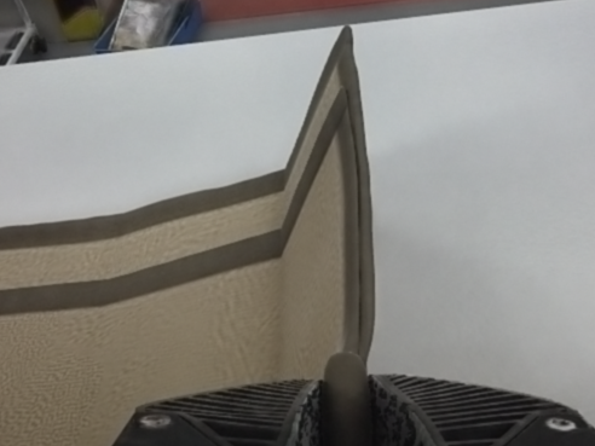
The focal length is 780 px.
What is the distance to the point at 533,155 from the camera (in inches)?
15.00

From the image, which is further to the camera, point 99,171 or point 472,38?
point 472,38

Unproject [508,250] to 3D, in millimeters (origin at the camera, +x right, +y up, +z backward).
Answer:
(93, -12, -339)

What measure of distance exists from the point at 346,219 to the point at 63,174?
23.3 centimetres

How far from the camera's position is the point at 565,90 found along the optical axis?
41.5 cm

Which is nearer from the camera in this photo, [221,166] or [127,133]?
[221,166]

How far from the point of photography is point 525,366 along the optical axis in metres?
0.295

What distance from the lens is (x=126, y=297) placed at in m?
0.343

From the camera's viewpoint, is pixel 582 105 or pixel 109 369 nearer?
pixel 109 369

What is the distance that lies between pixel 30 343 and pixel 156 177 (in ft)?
0.378

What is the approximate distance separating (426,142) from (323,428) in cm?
26.3

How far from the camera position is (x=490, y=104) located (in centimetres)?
41.5

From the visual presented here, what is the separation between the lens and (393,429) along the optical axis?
5.49 inches

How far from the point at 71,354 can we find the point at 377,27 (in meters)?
0.282

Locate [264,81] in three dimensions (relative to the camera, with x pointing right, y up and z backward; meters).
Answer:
(-0.020, 0.085, -0.464)

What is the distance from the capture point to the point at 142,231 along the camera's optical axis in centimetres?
37.4

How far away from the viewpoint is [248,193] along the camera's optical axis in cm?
36.7
